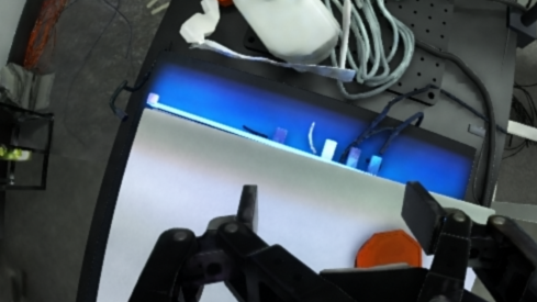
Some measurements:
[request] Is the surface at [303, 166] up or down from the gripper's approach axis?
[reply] Down.
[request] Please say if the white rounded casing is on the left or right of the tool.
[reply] Left.
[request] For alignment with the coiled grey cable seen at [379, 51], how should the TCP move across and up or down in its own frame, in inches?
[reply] 4.4 inches to the right and 2.8 inches up.
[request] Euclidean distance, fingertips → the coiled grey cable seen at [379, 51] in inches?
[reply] 12.0 inches.
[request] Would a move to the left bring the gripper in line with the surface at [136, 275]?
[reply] Yes.
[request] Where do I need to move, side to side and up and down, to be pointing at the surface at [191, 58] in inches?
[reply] 5.3 inches to the left and 2.3 inches up.
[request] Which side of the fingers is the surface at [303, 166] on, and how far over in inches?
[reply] 0.1 inches to the left.
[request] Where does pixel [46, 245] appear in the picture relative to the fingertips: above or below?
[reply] Below.
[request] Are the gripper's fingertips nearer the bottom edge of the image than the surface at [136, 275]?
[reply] No.
